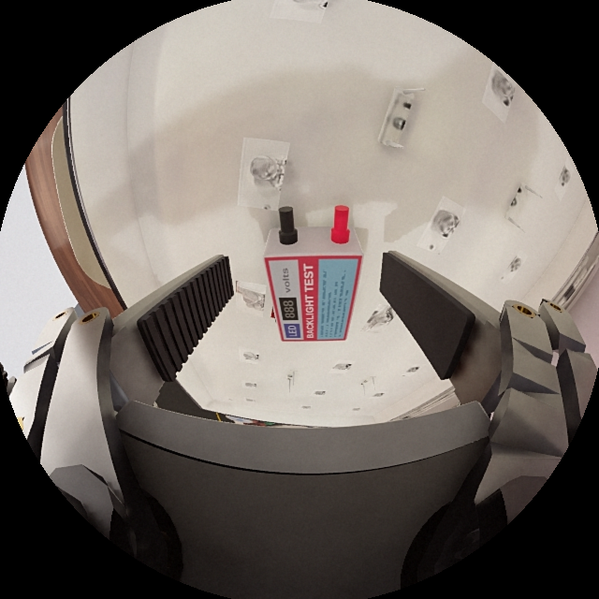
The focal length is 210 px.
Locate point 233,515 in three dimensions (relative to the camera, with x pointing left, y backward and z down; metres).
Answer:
(0.005, -0.010, 0.017)

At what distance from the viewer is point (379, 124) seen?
8.1 cm

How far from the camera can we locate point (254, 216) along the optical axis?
0.127m

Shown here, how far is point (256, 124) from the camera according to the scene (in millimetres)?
84

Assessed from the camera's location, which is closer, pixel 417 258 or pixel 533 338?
pixel 533 338

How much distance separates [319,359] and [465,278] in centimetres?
19.7

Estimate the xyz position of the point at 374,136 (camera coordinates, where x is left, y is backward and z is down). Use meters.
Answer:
(-0.041, -0.086, -0.089)

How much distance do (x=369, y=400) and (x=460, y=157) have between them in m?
0.447

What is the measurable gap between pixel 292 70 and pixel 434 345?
0.134 meters

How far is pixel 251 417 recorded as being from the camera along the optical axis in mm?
489

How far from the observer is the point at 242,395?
40.6cm

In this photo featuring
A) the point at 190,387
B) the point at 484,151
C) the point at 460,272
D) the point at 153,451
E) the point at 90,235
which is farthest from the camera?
the point at 190,387

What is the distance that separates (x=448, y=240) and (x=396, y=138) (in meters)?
0.089

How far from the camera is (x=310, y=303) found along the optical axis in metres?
0.140

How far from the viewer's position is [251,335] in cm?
22.9

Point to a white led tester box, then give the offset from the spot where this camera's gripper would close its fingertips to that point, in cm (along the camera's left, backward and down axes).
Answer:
(313, 312), offset (-0.6, -3.6, 2.6)

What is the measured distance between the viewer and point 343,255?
110mm

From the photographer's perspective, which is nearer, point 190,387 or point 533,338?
point 533,338
